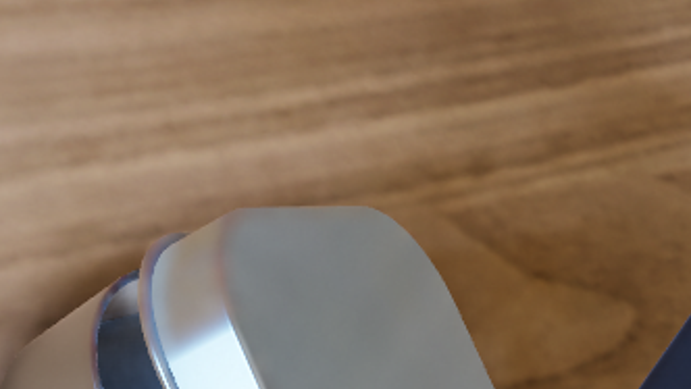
- depth reading for the spot at (188, 371): 23.5cm
- deeper object, the spot at (186, 277) vs the spot at (86, 132): The spot at (86, 132)
- viewer distance to the spot at (664, 152): 37.3cm
- camera-to-spot at (467, 300) distance: 32.2cm
